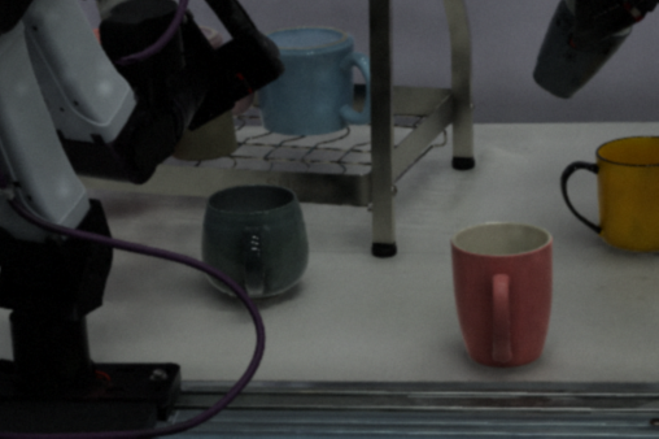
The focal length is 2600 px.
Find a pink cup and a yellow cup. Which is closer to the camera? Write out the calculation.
Pink cup: at (498, 283), depth ≈ 207.1 cm
Yellow cup: at (627, 226), depth ≈ 236.5 cm
Compare the depths: 207.1 < 236.5
Closer to the camera: pink cup
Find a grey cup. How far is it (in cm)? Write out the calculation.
Location: (554, 68)
Edges: (547, 29), (601, 67)
Span in the image = sqrt((601 - 547)^2 + (67 - 29)^2) = 66 px
Real span ≈ 6.0 cm
Depth = focal length * real span / span in the image = 2600 * 6.0 / 66 = 236.4 cm
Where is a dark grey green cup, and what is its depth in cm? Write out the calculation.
Location: (265, 253)
Edges: (199, 242), (308, 242)
Span in the image = 308 - 199 = 109 px
Real span ≈ 9.7 cm
Depth = focal length * real span / span in the image = 2600 * 9.7 / 109 = 231.4 cm
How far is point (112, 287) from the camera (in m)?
2.375
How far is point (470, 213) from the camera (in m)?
2.511
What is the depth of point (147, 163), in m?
2.130
